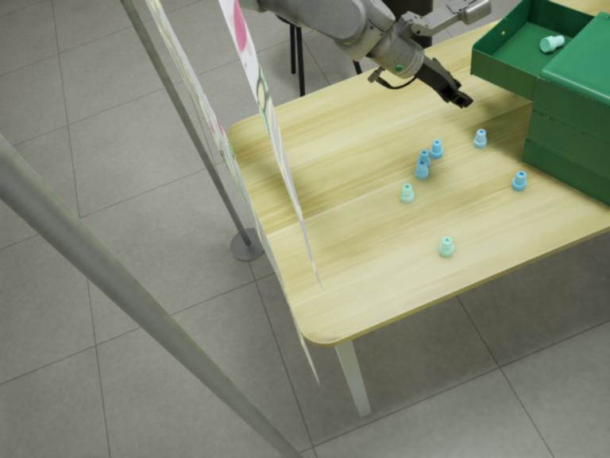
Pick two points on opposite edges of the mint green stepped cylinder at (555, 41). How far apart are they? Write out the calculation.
Physical span ≈ 4.3 cm
Edges: (541, 46), (564, 39)
Span in the image = √((564 - 541)² + (46 - 39)²) = 24 px
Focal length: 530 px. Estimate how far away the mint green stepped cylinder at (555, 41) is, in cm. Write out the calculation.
Depth = focal length × physical span / span in the image = 530 × 4.3 / 24 = 95.0 cm
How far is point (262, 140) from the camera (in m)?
1.231
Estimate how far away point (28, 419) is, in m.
1.754
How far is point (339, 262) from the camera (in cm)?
101.8
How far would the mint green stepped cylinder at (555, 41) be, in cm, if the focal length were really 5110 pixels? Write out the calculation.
Depth = focal length × physical span / span in the image = 5110 × 4.3 / 24 = 915.5 cm
